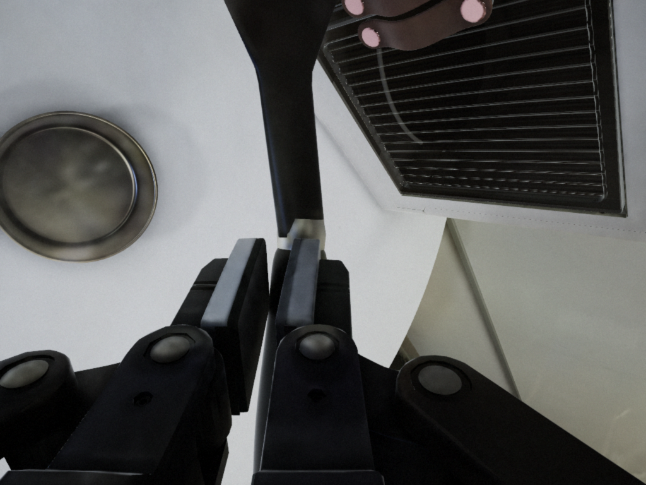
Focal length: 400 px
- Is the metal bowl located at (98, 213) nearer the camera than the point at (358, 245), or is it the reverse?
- the metal bowl located at (98, 213)
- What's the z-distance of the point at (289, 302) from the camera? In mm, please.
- 71 millimeters
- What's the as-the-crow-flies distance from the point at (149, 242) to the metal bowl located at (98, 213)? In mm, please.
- 43 millimeters
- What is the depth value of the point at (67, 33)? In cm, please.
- 25.2 centimeters
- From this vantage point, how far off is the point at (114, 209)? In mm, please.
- 285 millimeters
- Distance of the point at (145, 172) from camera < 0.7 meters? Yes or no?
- yes
